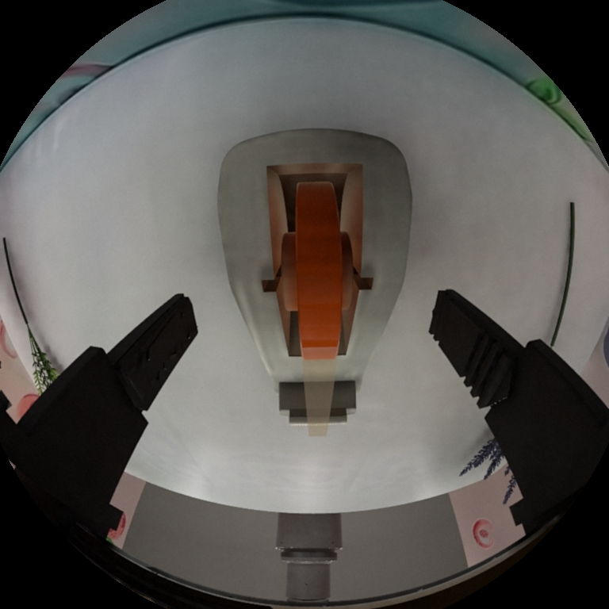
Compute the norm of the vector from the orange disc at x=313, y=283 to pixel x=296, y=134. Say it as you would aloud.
Thirty-seven millimetres

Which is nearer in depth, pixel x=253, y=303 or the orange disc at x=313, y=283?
The orange disc at x=313, y=283

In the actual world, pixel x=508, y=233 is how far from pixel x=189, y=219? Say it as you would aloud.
One hundred eighty-three millimetres

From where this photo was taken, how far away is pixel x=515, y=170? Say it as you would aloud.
Seventy-nine millimetres

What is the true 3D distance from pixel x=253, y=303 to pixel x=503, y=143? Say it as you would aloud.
One hundred fifty-nine millimetres

